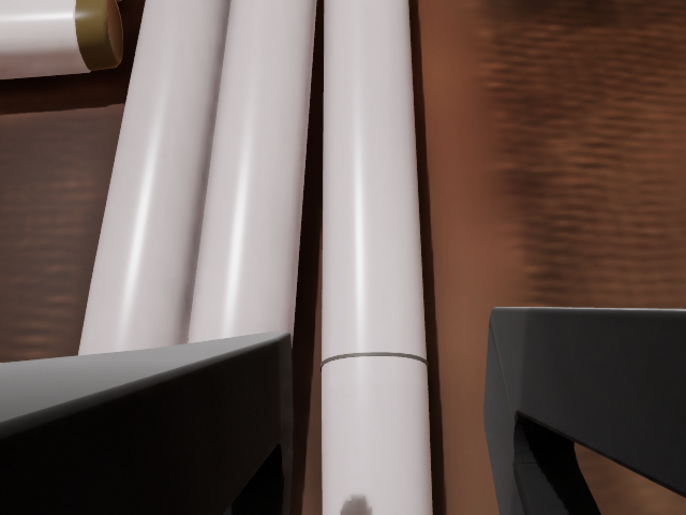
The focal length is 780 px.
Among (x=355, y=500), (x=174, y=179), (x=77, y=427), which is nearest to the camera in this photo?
(x=77, y=427)

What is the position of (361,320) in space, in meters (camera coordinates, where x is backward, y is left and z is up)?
(-0.115, -0.003, -0.009)

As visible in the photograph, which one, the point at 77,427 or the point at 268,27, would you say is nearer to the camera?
the point at 77,427

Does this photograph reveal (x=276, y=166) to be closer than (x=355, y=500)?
No

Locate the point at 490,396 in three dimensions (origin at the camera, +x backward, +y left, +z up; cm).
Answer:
(-8.5, -1.6, -1.5)

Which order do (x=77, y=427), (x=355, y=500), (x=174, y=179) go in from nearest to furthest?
(x=77, y=427) < (x=355, y=500) < (x=174, y=179)

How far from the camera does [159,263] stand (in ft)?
0.393

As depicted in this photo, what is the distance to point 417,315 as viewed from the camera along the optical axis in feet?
0.387

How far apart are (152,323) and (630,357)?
8.3cm

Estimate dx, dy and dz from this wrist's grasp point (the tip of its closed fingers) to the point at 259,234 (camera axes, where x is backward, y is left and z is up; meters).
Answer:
(-0.033, 0.018, 0.017)

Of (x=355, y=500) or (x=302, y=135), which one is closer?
(x=355, y=500)

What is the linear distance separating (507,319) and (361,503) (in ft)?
0.138

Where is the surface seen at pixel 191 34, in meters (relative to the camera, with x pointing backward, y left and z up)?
(-0.137, 0.027, 0.039)

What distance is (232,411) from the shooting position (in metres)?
0.049

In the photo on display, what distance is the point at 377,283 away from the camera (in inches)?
4.63

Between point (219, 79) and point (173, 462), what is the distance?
113 mm

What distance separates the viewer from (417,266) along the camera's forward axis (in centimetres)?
12.2

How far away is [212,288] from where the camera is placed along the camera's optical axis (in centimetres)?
11.8

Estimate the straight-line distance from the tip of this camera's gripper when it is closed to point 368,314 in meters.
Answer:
0.028

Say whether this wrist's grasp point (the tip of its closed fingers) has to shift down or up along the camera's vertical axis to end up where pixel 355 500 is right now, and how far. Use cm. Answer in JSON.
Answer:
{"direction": "down", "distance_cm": 1.9}

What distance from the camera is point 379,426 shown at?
10.9 cm

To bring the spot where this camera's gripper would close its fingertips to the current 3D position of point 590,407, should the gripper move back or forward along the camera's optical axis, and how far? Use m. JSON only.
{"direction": "back", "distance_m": 0.035}

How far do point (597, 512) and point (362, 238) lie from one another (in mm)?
61

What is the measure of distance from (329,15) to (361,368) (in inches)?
2.65

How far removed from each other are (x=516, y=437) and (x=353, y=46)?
84mm

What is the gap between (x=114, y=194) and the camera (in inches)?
4.96

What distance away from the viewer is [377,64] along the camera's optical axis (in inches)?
5.28
